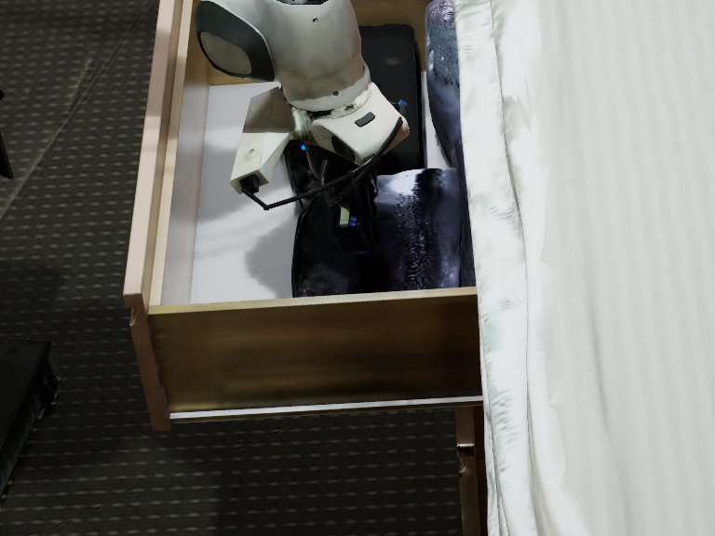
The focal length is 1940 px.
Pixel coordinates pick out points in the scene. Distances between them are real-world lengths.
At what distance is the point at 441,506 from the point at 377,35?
2.211ft

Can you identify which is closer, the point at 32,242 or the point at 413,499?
the point at 413,499

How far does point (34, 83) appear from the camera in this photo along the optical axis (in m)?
3.493

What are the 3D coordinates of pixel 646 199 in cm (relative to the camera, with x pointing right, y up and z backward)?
(18.9, 4.5, -127.3)

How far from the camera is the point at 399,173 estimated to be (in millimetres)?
2217

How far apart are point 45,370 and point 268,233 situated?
2.302ft

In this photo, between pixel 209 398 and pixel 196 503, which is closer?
pixel 209 398

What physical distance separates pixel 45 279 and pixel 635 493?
6.866ft

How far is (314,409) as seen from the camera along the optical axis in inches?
80.54

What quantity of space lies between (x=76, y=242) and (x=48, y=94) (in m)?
0.423

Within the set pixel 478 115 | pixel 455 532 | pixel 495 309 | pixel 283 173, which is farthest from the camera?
pixel 455 532

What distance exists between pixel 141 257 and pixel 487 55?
1.771 feet

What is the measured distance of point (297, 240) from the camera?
214.9 centimetres

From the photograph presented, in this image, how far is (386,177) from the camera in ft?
7.260

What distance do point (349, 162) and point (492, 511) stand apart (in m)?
0.658

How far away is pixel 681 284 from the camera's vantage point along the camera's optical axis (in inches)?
47.52

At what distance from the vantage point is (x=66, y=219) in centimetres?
319.7

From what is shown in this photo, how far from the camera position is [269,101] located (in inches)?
79.06

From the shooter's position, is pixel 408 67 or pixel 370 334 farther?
pixel 408 67

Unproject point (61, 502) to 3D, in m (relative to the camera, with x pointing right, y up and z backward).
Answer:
(-0.415, -0.329, -2.729)

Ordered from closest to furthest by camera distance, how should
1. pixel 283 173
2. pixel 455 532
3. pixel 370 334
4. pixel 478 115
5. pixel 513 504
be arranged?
pixel 513 504 → pixel 478 115 → pixel 370 334 → pixel 283 173 → pixel 455 532

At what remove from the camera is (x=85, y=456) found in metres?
2.791

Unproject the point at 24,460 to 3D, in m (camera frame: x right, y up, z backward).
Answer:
(-0.478, -0.276, -2.795)
